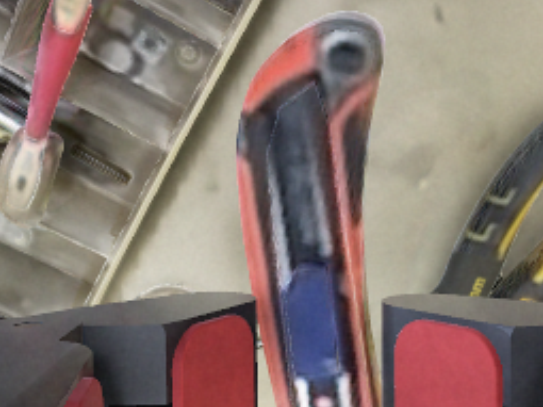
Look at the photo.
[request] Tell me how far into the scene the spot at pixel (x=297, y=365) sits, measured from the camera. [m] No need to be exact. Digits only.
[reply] 0.19
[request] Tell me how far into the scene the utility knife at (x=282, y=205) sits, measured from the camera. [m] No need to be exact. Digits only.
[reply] 0.18
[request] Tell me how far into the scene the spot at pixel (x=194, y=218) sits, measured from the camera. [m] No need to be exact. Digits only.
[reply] 0.29
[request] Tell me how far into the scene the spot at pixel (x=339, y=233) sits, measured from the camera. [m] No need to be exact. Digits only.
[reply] 0.18
